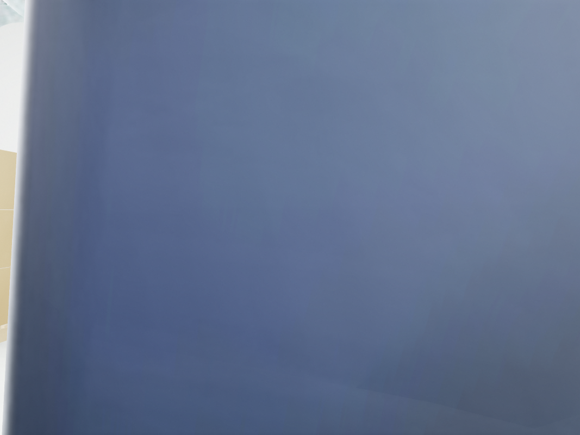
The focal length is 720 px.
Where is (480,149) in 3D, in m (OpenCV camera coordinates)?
(0.016, -0.006, 0.060)

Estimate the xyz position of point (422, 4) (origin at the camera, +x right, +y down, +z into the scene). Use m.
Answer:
(0.011, -0.018, 0.062)

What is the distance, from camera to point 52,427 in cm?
6.1

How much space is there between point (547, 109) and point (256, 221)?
0.026 m

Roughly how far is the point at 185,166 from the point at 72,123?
0.036 feet

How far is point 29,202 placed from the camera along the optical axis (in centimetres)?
6.3

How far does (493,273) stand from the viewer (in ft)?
0.194

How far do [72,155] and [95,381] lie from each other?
2.0 cm

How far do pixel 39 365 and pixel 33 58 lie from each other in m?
0.027

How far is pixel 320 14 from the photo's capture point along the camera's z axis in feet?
0.205

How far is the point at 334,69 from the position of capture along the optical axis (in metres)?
0.062

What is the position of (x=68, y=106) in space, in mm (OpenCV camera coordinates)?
(-19, -10, 64)

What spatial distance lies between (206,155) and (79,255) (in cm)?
1.4

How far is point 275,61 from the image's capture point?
0.205 feet

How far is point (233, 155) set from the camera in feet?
0.203

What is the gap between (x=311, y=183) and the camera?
6.1cm

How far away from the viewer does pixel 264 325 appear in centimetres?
6.0
